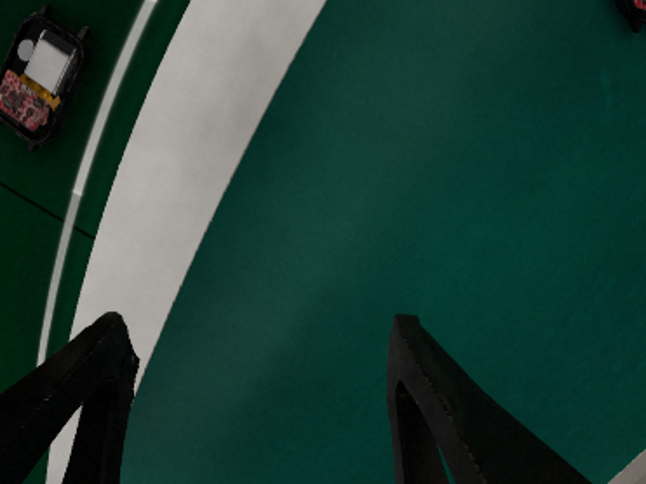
* **claw tip to the spot at pixel (331, 126) distance (inches):** 3.0
* **fingertip proximity winner the spot at pixel (56, 159) vs the spot at pixel (436, 173):** spot at pixel (436, 173)
